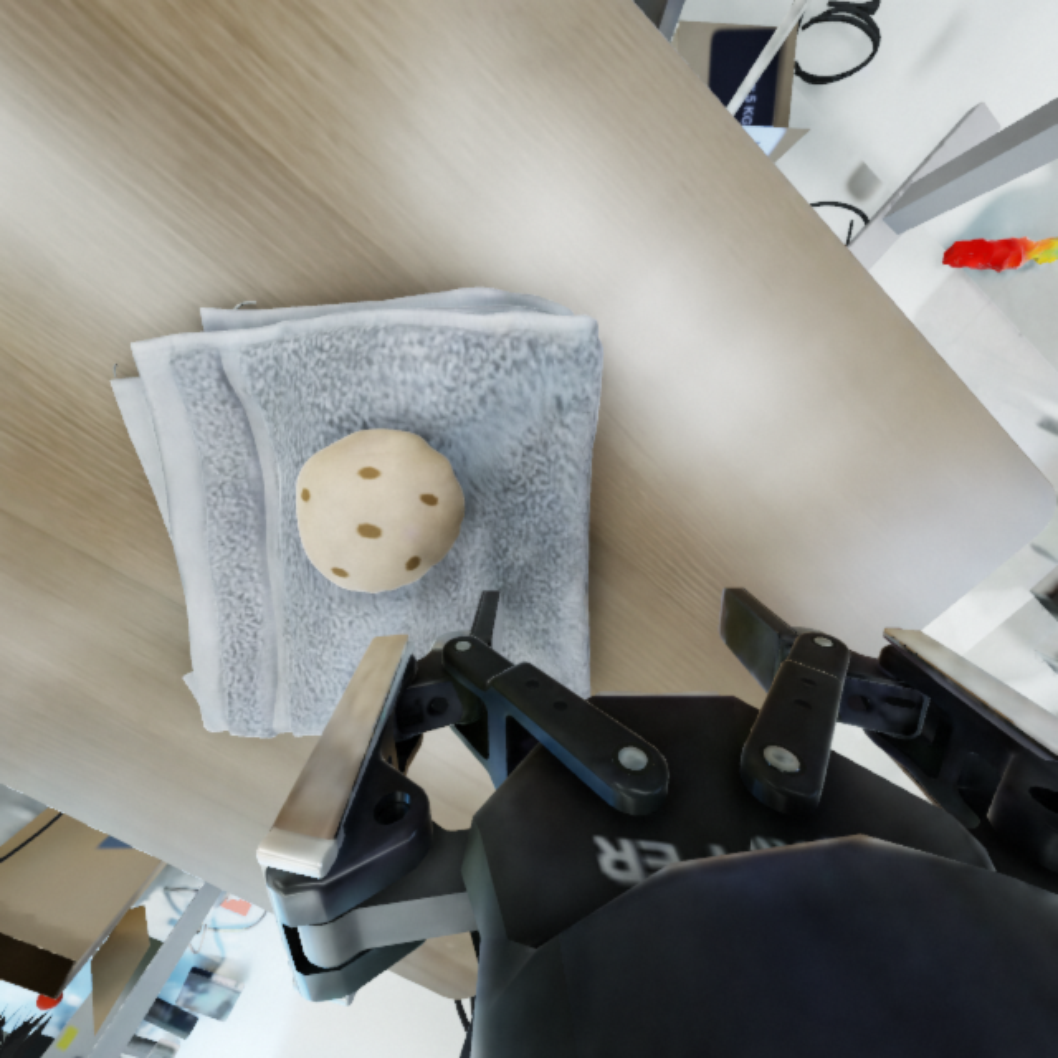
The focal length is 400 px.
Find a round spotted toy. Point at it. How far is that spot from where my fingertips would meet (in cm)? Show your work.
Where the fingertips would meet: pixel (607, 596), depth ≈ 17.0 cm
Round spotted toy: pixel (366, 501), depth ≈ 11.1 cm
Forward = object depth − fingertip depth = 11.1 − 17.0 = -5.9 cm
Right of the fingertips ≈ -7.9 cm
Down from the fingertips ≈ -3.6 cm
Distance = √(forward² + right² + down²) = √((-5.9)² + (-7.9)² + (-3.6)²) = 10.5 cm
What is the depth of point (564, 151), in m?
0.136
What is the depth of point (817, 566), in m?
0.179
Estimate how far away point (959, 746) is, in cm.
8.6
